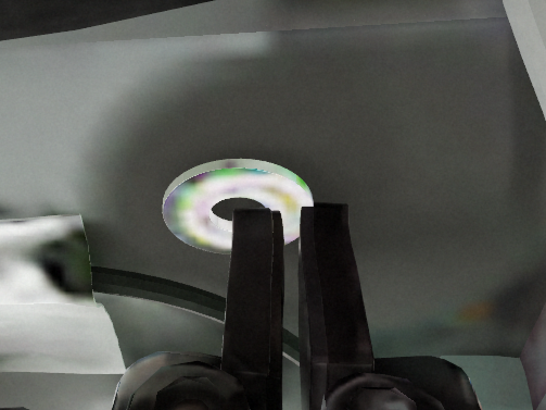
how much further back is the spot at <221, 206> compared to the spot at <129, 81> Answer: by 21 mm
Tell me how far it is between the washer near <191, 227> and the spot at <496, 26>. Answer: 53 mm or so.
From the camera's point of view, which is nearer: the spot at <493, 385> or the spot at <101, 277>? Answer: The spot at <101, 277> is closer to the camera.
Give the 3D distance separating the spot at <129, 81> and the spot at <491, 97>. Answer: Just about 47 mm.
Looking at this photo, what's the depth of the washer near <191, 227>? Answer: 118 mm or so.
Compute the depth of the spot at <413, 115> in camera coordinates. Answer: The camera is 104 mm from the spot at <413, 115>.
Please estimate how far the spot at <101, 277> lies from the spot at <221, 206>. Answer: Roughly 25 mm in a straight line.
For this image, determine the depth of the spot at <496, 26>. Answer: About 92 mm.
